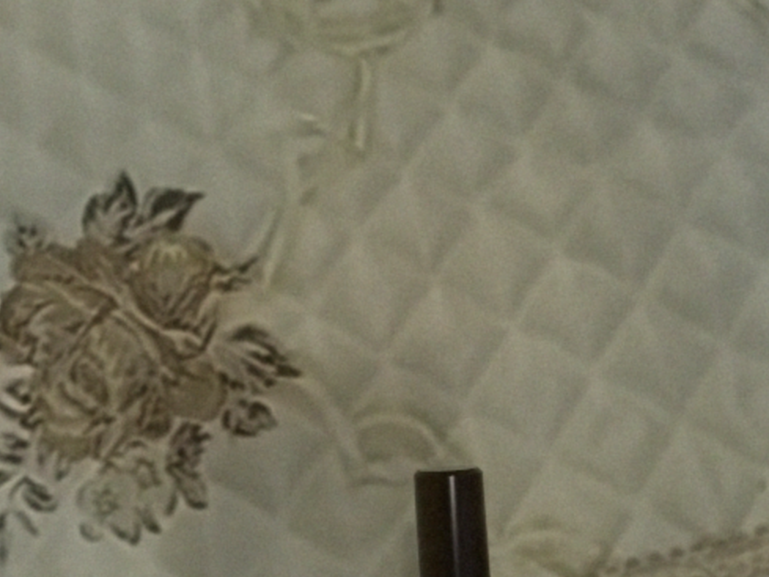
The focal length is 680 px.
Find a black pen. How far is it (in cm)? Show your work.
Position in the image: (466, 573)
Edge pixels: (418, 568), (488, 563)
Size in pixels = √((488 - 418)² + (568 - 563)²) = 70 px
Real size ≈ 1.4 cm
Depth = focal length × real size / size in pixels = 680 × 1.4 / 70 = 13.6 cm
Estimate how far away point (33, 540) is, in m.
0.212
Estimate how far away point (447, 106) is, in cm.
24.3
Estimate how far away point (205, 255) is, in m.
0.233
